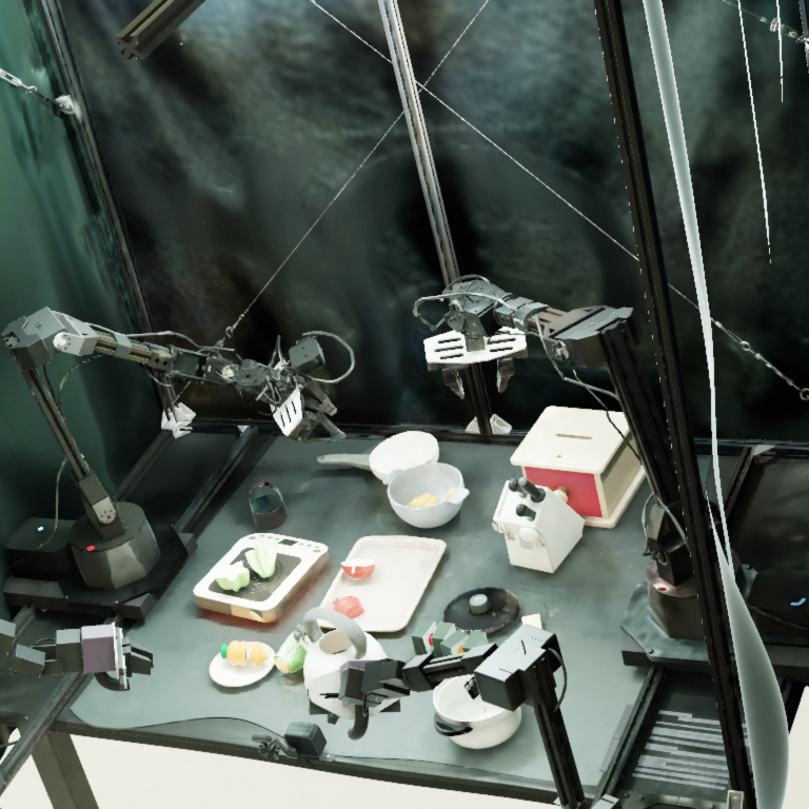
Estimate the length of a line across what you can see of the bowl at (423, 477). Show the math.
Real span ≈ 11.6 cm
Edges: (393, 506), (463, 480)
Span in pixels = √((463 - 393)² + (506 - 480)²) = 75 px
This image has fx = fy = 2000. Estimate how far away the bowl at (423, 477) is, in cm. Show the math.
Depth = focal length · real span / span in pixels = 2000 · 11.6 / 75 = 309.3 cm
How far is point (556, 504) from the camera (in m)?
2.908
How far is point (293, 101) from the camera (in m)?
3.065
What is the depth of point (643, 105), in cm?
282.0
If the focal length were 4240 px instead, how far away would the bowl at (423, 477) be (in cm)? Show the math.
Depth = focal length · real span / span in pixels = 4240 · 11.6 / 75 = 655.8 cm
